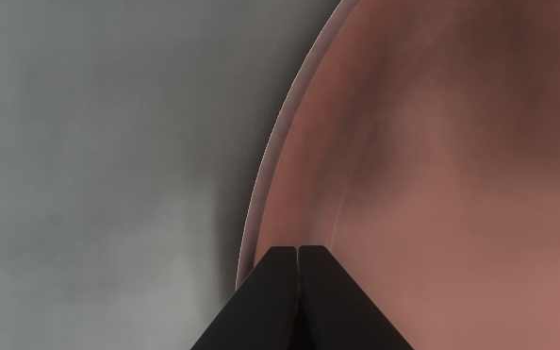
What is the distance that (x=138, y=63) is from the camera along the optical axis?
120 mm

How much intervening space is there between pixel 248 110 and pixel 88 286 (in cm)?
4.7

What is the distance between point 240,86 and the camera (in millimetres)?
124

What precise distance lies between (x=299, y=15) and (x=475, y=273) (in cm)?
6.5

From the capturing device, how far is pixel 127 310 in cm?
12.1

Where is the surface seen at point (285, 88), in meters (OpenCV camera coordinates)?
(0.001, -0.018, 0.125)

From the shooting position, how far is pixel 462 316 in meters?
0.127

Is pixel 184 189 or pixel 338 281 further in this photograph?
pixel 184 189

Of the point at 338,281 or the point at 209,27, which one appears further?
the point at 209,27

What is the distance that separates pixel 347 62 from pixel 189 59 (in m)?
0.032

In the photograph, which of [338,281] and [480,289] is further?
[480,289]

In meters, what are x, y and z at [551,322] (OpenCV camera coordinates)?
(0.058, 0.031, 0.129)

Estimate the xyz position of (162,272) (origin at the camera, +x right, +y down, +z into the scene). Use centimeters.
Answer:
(-2.3, 1.9, 12.2)

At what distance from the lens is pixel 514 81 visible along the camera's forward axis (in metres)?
0.127

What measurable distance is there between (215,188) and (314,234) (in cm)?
2.2

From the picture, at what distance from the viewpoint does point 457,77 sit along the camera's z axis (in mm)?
126

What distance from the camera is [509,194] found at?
0.419 ft

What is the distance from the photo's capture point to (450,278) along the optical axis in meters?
0.127

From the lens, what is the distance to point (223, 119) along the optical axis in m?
0.123

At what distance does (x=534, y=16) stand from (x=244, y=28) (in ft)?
0.199

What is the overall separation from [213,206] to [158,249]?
0.045ft
